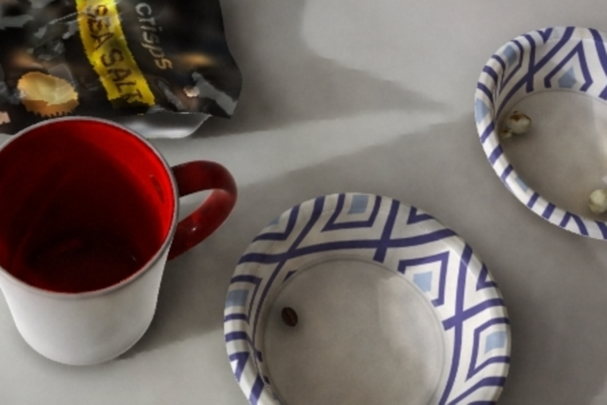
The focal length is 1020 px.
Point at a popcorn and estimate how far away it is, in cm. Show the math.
Location: (523, 126)
Edges: (503, 138), (526, 115)
Size in pixels = √((526 − 503)² + (138 − 115)²) = 33 px
Real size ≈ 2.1 cm
Distance from the camera = focal length × real size ÷ size in pixels = 1020 × 2.1 ÷ 33 = 64.9 cm
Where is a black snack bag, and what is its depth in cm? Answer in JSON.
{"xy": [152, 62], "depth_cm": 57.7}
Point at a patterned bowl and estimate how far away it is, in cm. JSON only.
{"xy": [596, 76], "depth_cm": 65.8}
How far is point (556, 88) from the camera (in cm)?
66.3
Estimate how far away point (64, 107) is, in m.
0.562
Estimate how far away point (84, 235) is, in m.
0.553
